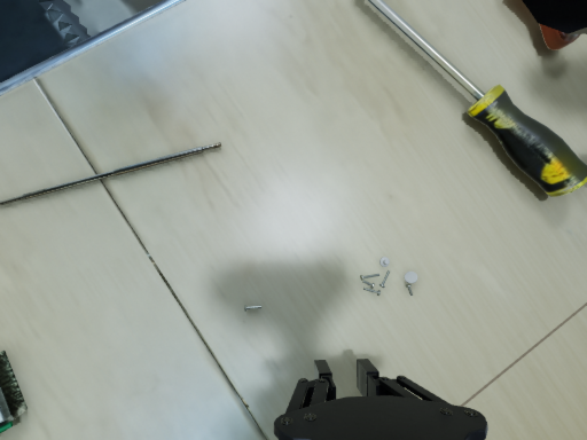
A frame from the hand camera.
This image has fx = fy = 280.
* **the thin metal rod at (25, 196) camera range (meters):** 0.204
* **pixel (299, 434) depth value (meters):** 0.106
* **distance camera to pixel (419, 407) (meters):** 0.125
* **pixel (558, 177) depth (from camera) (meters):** 0.216
